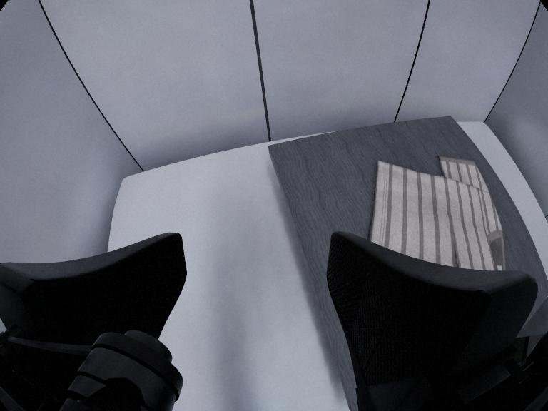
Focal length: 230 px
the spot at pixel <259, 118> distance to camera (cm) = 57
closer one (the spot at pixel <343, 70>, the spot at pixel <252, 391>) = spot at pixel <252, 391>
distance from camera to the spot at pixel <250, 240> (cm) = 42
the spot at pixel <121, 172> depth (cm) = 52
